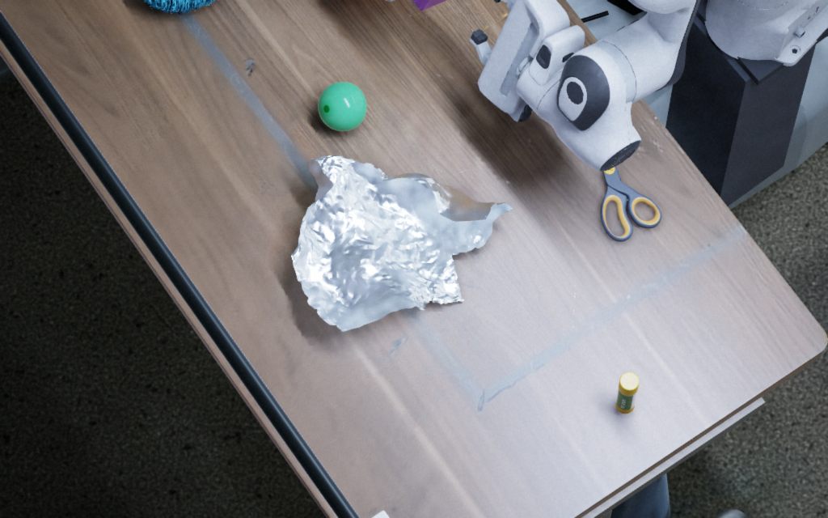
the green balloon est. width = 7 cm
the silver aluminum foil depth estimate = 449 cm
camera depth of the green balloon = 452 cm
